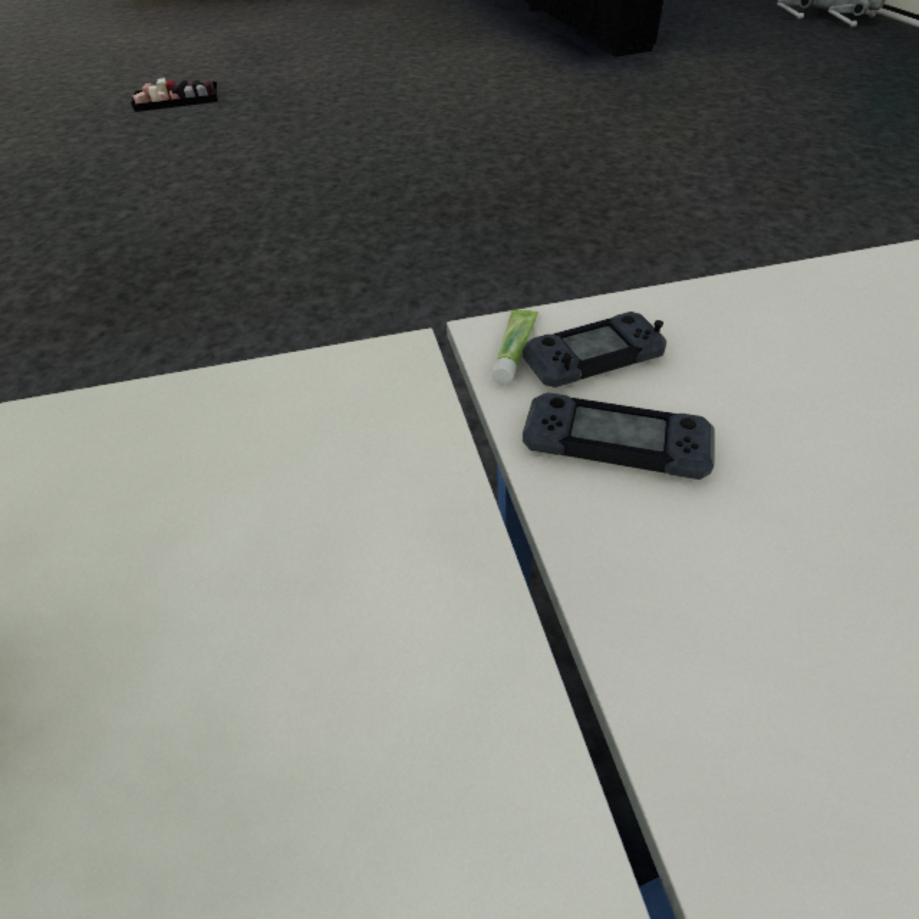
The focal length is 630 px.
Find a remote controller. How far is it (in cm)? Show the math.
Location: (588, 349)
Edges: (529, 366), (660, 331)
Size in the image = √((660 − 529)² + (366 − 331)²) = 136 px
Physical size ≈ 17.7 cm
Depth = focal length × physical size / size in the image = 630 × 17.7 / 136 = 82.0 cm
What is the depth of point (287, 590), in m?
0.600
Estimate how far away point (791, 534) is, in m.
0.623
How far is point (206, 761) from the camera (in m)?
0.497
